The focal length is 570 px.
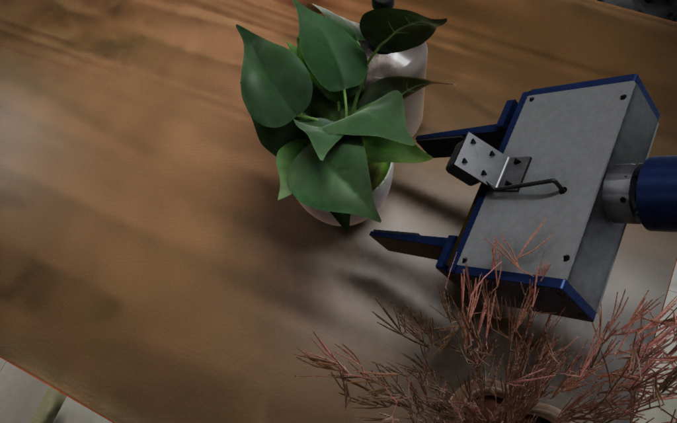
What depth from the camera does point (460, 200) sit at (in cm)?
55.3

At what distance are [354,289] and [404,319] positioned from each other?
7.79 inches

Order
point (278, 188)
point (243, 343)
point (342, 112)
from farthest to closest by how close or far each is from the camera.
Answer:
1. point (278, 188)
2. point (243, 343)
3. point (342, 112)

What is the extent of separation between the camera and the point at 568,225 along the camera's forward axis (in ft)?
1.09

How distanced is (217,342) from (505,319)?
26.0 cm

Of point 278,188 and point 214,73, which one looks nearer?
point 278,188

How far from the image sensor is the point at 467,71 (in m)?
0.61

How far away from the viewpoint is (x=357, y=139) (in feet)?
1.28

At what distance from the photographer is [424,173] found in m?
0.57

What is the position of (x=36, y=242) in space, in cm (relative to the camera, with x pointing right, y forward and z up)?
(-30.7, 57.9, -3.2)

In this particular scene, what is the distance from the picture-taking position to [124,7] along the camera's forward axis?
0.69m

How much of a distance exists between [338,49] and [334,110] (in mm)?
50

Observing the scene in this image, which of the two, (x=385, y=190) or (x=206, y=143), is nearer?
(x=385, y=190)

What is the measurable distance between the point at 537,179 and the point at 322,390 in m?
0.26

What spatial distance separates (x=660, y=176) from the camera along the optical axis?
1.017 ft

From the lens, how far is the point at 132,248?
0.57 meters

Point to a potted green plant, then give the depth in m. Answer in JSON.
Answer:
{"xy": [343, 133], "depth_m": 0.389}

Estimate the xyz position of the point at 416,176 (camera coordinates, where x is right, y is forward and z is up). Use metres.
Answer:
(0.077, 0.568, 0.035)
